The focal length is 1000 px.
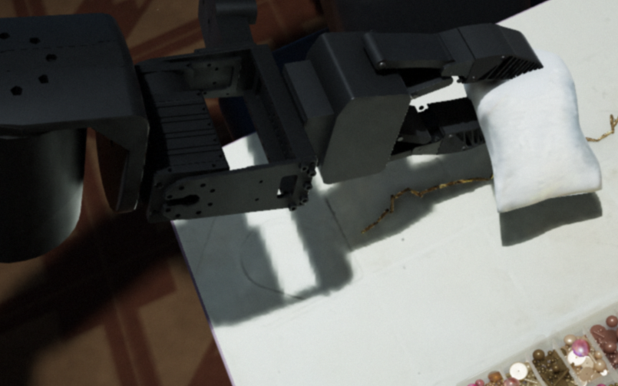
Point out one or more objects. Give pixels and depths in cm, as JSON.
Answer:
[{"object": "white cushion", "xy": [546, 148], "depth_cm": 63.3}, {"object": "gold link chain", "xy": [613, 131], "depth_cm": 73.2}]

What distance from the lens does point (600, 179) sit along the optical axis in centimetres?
65.6

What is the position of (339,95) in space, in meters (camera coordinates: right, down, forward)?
(0.018, -0.056, 0.576)

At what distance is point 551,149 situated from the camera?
0.634 meters

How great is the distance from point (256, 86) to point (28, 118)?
0.613ft

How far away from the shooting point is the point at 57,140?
49.5 cm

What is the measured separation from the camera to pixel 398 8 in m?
0.858

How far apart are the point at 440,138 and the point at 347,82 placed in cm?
10.7

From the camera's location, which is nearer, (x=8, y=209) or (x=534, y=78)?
(x=8, y=209)

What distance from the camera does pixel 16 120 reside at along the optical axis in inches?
18.67

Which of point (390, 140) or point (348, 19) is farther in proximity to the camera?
point (348, 19)

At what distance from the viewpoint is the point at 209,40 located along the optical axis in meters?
0.654

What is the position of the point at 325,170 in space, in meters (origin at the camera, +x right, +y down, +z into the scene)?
(0.010, -0.014, 0.617)

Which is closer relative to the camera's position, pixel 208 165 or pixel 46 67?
pixel 46 67

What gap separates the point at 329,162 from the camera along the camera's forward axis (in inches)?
24.05

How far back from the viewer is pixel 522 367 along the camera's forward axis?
2.123 ft

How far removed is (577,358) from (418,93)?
0.201 metres

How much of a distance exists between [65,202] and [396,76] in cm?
20.2
